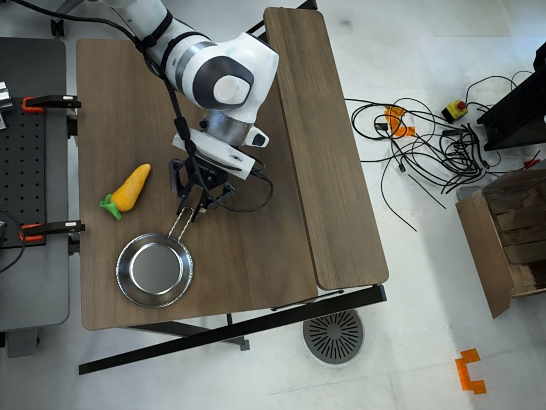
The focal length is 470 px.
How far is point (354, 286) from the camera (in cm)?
83.6
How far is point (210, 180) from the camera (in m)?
0.86
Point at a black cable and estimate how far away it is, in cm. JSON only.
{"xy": [5, 212], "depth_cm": 75.6}
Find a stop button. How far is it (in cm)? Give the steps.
Pixel: (451, 115)
Opposite edges: (445, 117), (466, 104)
Span in the image = √((466 − 445)² + (117 − 104)²) = 25 px
Actual span ≈ 10.6 cm
Distance from the camera = focal length × actual span ÷ span in the image = 470 × 10.6 ÷ 25 = 199.3 cm
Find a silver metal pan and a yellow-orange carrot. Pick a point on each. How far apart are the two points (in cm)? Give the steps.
Silver metal pan: at (154, 274), depth ≈ 84.4 cm
Yellow-orange carrot: at (129, 193), depth ≈ 88.2 cm
Gap in the image plane ≈ 15.7 cm
Depth gap = 88.2 − 84.4 = 3.8 cm
Distance = √(gap in the image plane² + depth gap²) = √(15.7² + 3.8²) = 16.2 cm
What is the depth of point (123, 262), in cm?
84.5
